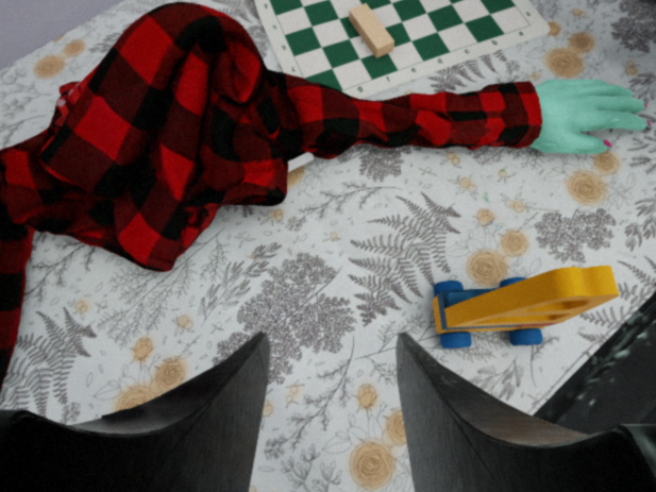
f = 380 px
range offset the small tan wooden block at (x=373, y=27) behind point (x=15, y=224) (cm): 8.7
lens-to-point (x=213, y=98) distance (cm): 33.4
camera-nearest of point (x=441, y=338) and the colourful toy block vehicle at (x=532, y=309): colourful toy block vehicle at (x=532, y=309)
